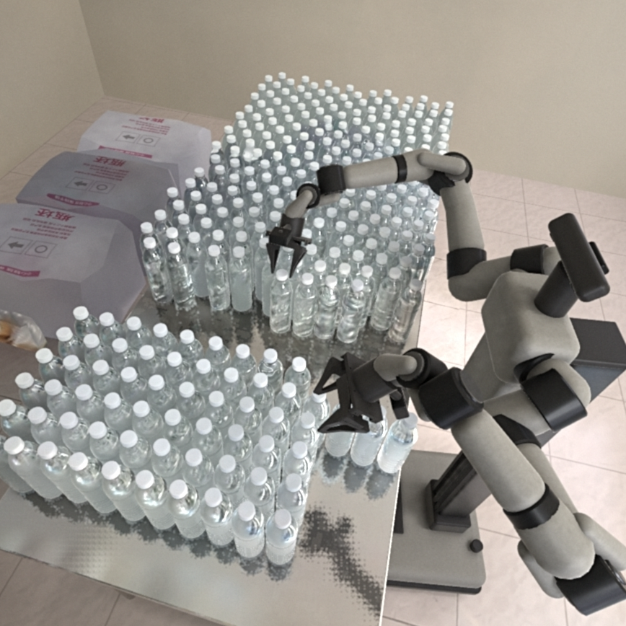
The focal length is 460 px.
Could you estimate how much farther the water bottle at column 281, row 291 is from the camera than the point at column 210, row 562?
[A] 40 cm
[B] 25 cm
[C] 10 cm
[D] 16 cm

B

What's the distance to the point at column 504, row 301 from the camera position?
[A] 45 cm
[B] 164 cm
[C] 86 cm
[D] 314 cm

C

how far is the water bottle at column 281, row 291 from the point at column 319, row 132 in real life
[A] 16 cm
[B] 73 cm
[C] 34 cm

B

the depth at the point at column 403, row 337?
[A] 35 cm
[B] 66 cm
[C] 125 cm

C

